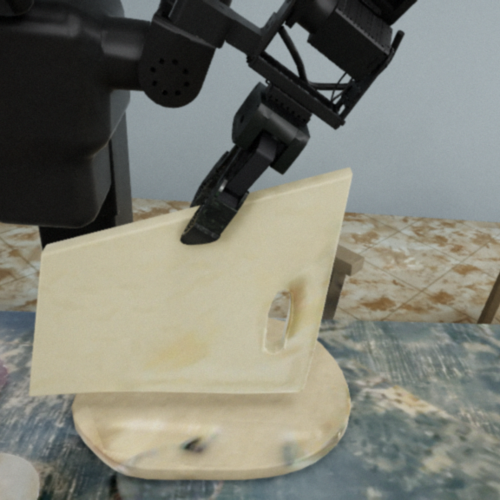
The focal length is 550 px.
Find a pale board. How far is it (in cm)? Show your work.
Position in the image: (133, 298)
Edges: (39, 282), (329, 280)
Size in pixels = √((329 − 39)² + (282 − 280)²) = 290 px
Physical size ≈ 30.6 cm
Depth = focal length × physical size ÷ size in pixels = 550 × 30.6 ÷ 290 = 58.0 cm
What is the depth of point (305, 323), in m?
0.644
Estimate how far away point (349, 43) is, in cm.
47.1
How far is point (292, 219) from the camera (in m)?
0.567
